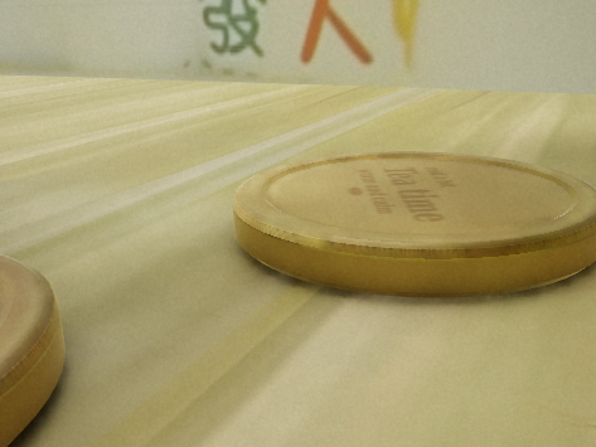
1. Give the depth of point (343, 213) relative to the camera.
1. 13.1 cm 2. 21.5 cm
1
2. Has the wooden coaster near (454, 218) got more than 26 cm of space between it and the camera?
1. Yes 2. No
2
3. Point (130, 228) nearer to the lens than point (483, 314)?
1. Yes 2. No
2
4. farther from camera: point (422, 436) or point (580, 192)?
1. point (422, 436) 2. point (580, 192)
2
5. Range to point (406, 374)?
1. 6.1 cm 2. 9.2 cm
2
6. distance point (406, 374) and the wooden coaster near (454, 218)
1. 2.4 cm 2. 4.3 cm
2
